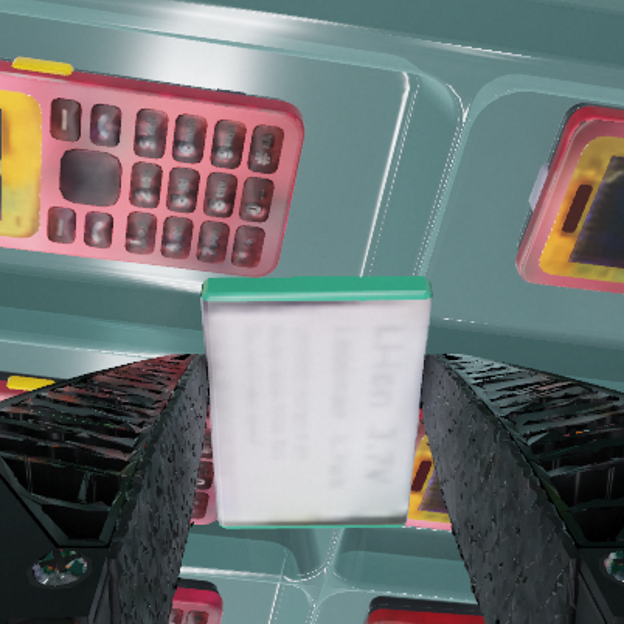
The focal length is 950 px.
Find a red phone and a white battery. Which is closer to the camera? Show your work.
Red phone: at (210, 208), depth ≈ 23.4 cm
White battery: at (297, 457), depth ≈ 16.3 cm
Depths: 16.3 < 23.4
Closer to the camera: white battery
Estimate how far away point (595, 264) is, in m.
0.242
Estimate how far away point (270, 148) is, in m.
0.224
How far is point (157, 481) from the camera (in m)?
0.108
